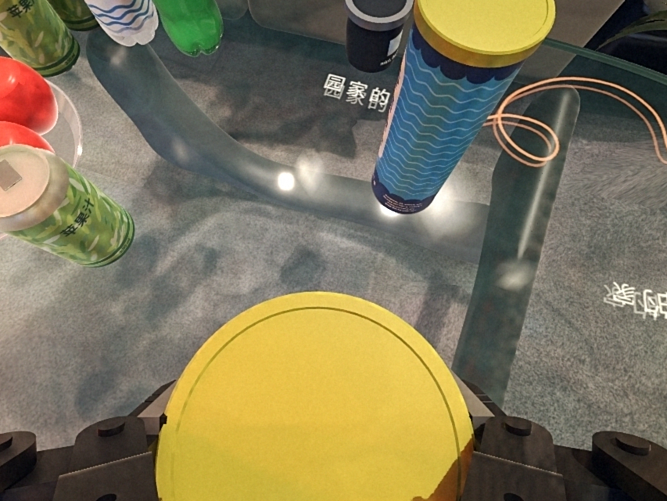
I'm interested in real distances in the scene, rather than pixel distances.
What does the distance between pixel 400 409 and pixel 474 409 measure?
0.018 metres

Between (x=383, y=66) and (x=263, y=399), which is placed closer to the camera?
(x=263, y=399)

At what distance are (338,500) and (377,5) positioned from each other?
0.418 meters

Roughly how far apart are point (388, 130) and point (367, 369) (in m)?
0.235

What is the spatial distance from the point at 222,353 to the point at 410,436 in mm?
47

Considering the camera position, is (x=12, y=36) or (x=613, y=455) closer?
(x=613, y=455)

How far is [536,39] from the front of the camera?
0.181m

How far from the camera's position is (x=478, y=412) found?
0.275ft

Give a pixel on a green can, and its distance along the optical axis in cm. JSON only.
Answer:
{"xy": [80, 218], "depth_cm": 27.3}

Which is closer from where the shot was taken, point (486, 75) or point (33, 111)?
point (486, 75)

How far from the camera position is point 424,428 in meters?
0.081

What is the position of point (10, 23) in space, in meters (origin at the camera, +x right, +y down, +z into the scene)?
(-0.309, -0.216, 0.340)

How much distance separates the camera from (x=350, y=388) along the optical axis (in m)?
0.083

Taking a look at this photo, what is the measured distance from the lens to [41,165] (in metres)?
0.250

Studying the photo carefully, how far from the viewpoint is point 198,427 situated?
8.0cm

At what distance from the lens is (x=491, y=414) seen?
0.083 meters

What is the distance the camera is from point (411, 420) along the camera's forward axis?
8.1 centimetres

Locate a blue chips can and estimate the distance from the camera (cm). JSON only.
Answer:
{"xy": [447, 47], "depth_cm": 18.3}

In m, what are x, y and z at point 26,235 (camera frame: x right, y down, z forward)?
(-0.218, -0.011, 0.252)
